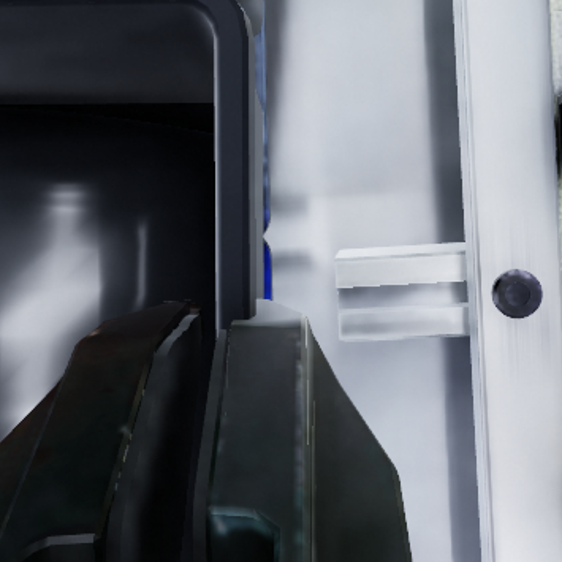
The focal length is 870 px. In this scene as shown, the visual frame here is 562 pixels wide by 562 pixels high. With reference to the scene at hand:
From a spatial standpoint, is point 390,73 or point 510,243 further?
point 390,73

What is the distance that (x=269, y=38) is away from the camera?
0.948 ft

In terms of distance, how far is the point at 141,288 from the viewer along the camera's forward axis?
0.122m

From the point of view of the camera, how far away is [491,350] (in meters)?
0.230

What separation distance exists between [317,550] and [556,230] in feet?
0.584

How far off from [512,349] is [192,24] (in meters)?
0.161

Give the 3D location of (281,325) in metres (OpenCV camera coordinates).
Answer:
(0.000, 0.004, 0.083)

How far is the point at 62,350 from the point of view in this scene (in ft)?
0.391

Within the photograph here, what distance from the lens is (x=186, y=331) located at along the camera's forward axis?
3.76 inches

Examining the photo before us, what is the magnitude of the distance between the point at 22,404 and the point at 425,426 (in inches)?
7.88

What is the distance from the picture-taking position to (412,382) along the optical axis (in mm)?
295

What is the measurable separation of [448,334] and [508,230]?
0.040 metres

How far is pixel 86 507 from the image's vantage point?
0.062 m

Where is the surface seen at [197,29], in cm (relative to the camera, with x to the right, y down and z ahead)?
(-0.9, -2.8, 9.4)

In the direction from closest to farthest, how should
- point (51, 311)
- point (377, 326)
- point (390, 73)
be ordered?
point (51, 311), point (377, 326), point (390, 73)

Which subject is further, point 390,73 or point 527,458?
point 390,73

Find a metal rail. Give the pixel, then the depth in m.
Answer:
(496, 73), 0.223 m

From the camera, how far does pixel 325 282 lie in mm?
295
